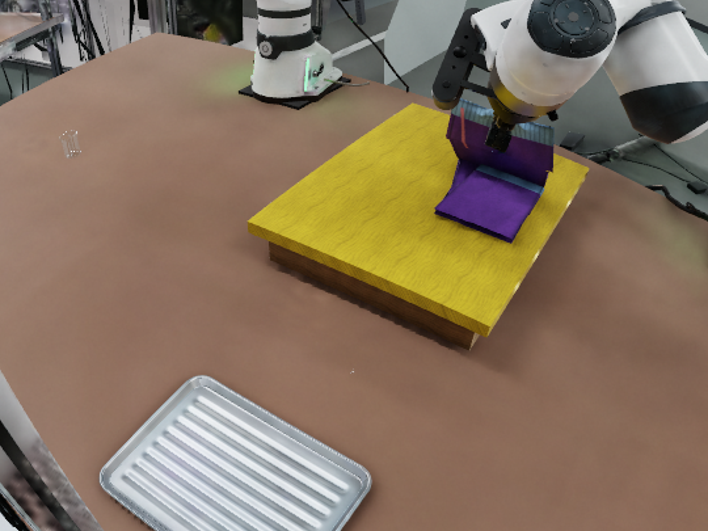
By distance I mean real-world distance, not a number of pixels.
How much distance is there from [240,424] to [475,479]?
0.892 ft

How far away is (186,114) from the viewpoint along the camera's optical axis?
123.8 centimetres

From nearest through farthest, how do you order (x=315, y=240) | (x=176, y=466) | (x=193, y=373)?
(x=176, y=466) → (x=193, y=373) → (x=315, y=240)

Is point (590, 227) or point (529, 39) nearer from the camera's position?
point (529, 39)

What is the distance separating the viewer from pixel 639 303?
84.7 cm

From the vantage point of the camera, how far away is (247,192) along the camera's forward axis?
100.3 centimetres

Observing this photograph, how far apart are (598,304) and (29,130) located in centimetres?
123.8

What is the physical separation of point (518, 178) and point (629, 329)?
289 millimetres

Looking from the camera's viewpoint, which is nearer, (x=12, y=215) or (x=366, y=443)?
(x=366, y=443)

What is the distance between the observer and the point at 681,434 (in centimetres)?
65.9

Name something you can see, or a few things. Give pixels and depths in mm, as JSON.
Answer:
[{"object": "board", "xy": [387, 256], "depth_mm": 765}, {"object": "grey ridged tray", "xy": [185, 472], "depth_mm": 590}]

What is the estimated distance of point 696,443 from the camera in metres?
0.649

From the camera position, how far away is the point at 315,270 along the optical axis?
2.703ft

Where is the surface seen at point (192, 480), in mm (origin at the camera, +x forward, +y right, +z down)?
(583, -177, 223)

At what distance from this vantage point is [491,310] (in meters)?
0.699

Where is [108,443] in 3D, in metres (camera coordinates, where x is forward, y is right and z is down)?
(0.616, -0.286, 0.192)

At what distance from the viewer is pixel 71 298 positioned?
2.614 ft

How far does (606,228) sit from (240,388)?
2.289 ft
